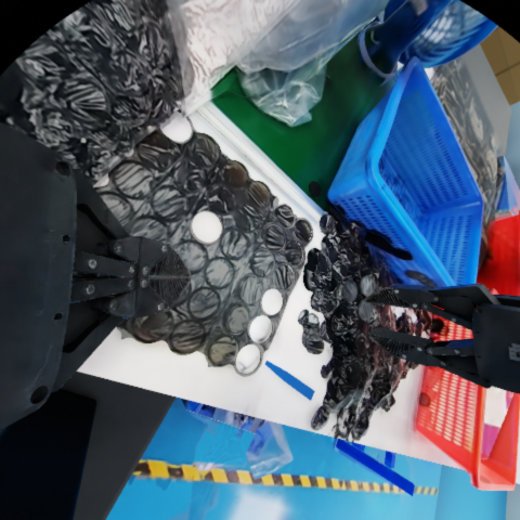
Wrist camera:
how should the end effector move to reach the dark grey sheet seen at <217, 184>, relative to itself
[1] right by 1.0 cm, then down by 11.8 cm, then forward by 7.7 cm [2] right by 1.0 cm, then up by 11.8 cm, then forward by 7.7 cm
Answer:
2
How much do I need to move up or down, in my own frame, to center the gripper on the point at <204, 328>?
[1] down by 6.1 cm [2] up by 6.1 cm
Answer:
1
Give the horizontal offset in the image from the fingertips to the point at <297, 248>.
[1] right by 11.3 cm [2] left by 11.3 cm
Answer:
1
